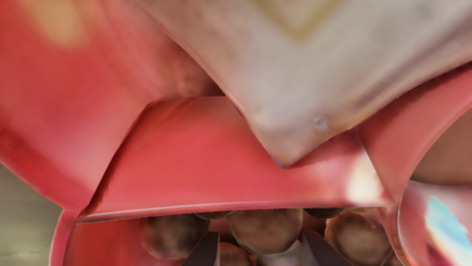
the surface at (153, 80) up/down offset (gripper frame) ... 0.051 metres up
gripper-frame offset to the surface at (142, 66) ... 0.035 metres left, 0.056 metres up, 0.012 metres forward
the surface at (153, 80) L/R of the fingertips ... left
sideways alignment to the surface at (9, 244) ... 0.116 metres left
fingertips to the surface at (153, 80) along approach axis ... 0.013 metres
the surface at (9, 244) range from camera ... 0.179 metres
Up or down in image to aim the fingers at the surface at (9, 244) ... down
